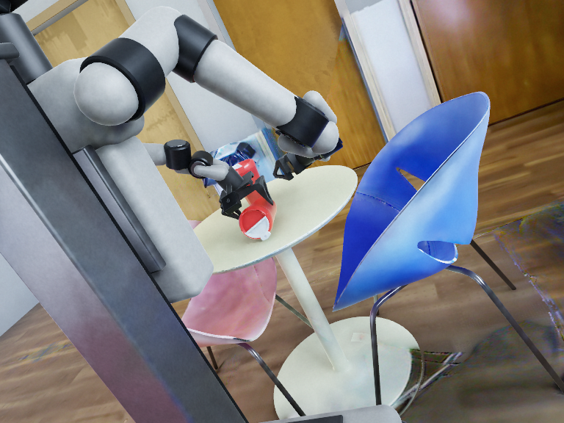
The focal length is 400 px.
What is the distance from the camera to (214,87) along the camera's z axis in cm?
64.9

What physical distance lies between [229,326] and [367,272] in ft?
1.89

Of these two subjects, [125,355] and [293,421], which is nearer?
[125,355]

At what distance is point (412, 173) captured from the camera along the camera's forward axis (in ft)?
4.35

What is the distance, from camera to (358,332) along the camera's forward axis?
5.151 feet

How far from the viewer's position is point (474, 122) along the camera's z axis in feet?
3.48

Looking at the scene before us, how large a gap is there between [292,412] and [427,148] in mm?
978

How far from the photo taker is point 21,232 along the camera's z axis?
504 millimetres

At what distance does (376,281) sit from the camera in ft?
3.22

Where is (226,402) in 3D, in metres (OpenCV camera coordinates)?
(-0.097, 0.334, 0.703)

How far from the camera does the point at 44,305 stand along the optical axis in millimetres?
556

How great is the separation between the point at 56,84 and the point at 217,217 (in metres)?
0.84

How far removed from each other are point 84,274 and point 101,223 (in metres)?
0.08

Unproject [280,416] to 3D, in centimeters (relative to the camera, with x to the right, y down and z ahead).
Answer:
(-0.4, 69.9, 137.5)

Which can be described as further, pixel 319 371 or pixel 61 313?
pixel 319 371

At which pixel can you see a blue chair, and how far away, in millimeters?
[401, 238], 908 millimeters

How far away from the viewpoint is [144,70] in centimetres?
52.9

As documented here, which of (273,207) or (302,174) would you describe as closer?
(273,207)
